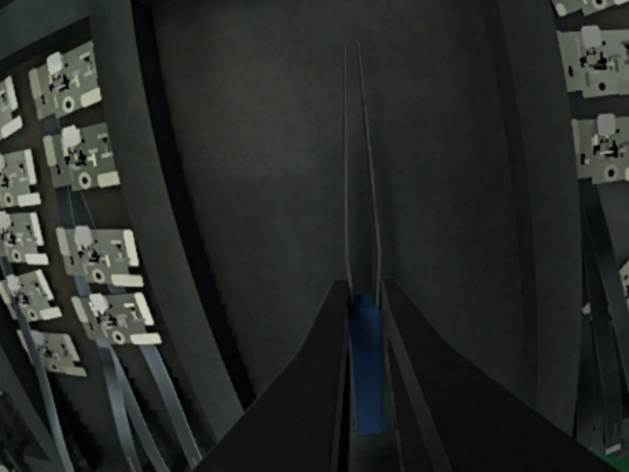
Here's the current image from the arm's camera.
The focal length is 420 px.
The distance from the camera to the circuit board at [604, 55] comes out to ten centimetres.
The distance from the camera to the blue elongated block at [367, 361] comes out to eleven centimetres.
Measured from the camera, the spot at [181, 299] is thirteen centimetres away.
